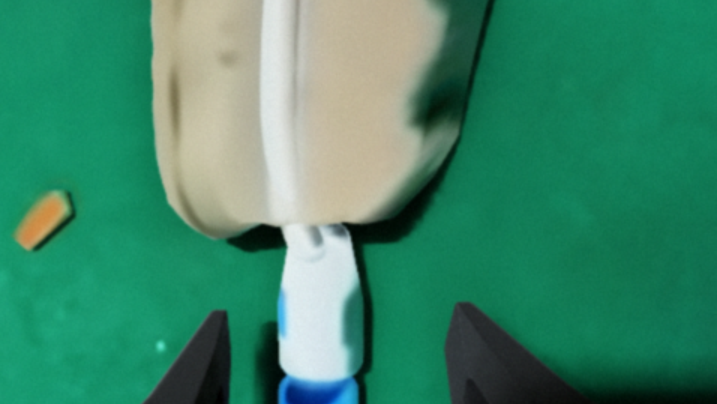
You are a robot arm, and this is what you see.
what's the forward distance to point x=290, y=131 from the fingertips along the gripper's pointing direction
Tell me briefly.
Roughly 0.6 inches ahead of the tips.

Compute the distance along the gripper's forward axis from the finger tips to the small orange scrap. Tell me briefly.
Roughly 1.1 inches.

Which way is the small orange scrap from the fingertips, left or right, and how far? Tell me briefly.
2.7 inches to the left, more or less.

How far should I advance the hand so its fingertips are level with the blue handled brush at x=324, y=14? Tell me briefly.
About 1.0 inches, forward only.

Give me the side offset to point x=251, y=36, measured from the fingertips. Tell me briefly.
About 0.7 inches to the left.

